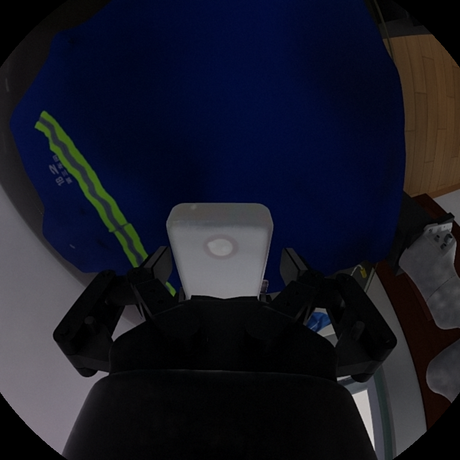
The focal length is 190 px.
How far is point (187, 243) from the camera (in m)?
0.130
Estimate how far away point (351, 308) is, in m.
0.073
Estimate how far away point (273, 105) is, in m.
0.197
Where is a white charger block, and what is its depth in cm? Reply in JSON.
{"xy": [238, 232], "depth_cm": 12.4}
